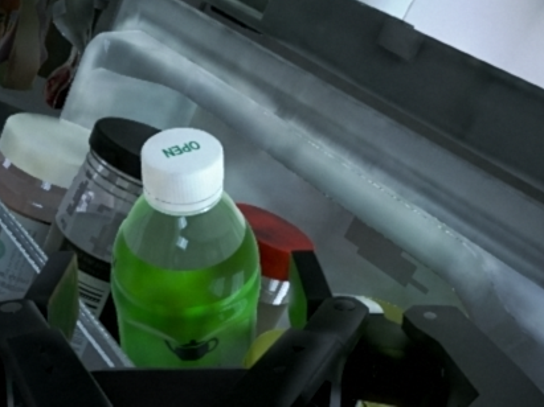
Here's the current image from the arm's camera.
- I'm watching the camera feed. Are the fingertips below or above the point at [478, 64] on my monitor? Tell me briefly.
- In the photo, the fingertips are below the point at [478, 64].
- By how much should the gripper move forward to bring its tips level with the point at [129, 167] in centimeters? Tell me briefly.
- 11.7 centimeters.
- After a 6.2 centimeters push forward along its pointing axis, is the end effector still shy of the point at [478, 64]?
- Yes.
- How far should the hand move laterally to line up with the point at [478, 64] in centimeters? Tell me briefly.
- Maybe 13.7 centimeters to the right.
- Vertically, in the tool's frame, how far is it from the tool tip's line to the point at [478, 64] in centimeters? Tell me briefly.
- You need 5.0 centimeters up.
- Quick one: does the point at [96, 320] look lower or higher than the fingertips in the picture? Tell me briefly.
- In the picture, the point at [96, 320] appears lower than the fingertips.
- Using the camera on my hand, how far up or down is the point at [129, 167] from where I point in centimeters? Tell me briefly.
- That's 0.4 centimeters up, gripper frame.
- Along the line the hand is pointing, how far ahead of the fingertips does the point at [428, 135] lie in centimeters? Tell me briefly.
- Approximately 24.7 centimeters.
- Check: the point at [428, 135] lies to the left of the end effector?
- No.
